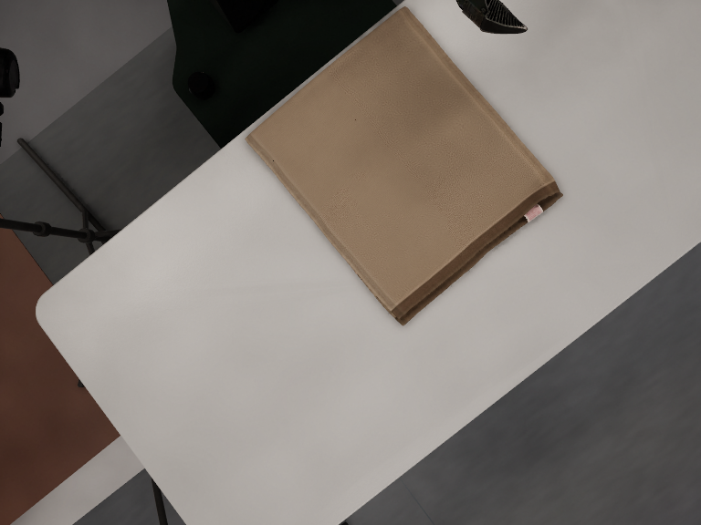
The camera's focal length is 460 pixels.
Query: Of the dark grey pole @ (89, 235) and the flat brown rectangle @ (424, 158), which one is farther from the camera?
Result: the dark grey pole
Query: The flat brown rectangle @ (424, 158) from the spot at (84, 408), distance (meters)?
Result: roughly 1.47m
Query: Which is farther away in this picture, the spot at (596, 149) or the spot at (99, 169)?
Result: the spot at (99, 169)
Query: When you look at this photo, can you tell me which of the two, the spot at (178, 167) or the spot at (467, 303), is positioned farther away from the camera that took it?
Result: the spot at (178, 167)
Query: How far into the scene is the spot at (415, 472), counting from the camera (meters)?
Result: roughly 1.51m
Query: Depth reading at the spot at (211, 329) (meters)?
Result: roughly 0.75m
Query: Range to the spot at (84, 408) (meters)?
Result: roughly 1.56m
